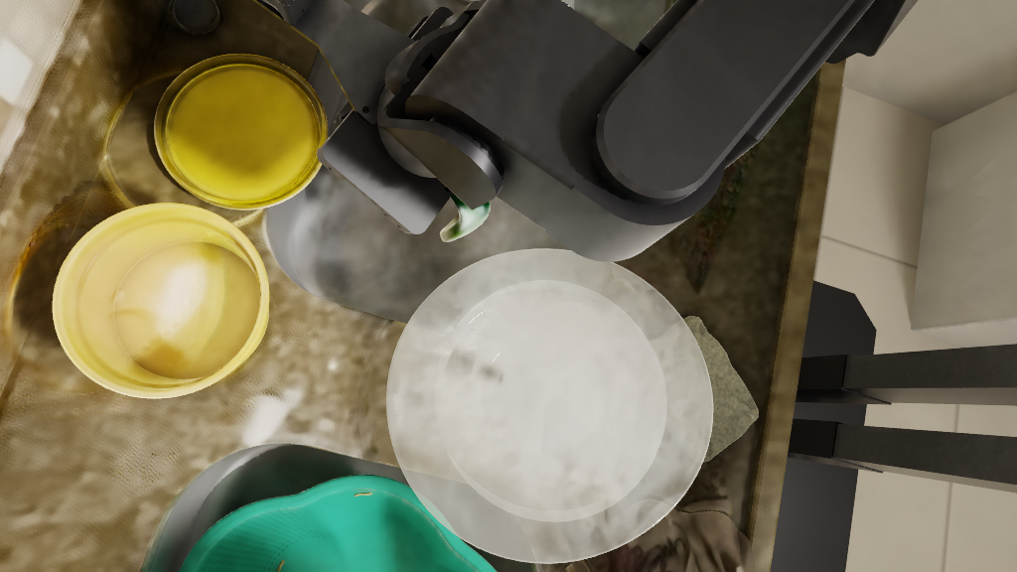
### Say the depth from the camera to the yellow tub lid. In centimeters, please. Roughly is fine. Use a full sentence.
Relative to the camera, the yellow tub lid sits at a depth of 44 cm.

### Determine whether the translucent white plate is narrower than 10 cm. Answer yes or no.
No

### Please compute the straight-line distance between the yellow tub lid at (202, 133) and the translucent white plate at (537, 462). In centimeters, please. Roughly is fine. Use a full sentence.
Taking depth into account, the yellow tub lid at (202, 133) and the translucent white plate at (537, 462) are 33 cm apart.

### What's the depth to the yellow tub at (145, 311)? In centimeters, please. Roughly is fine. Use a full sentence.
The photo places the yellow tub at (145, 311) at a depth of 39 cm.

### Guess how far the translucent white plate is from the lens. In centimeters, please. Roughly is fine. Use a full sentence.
From where the picture was taken, the translucent white plate is about 41 cm away.

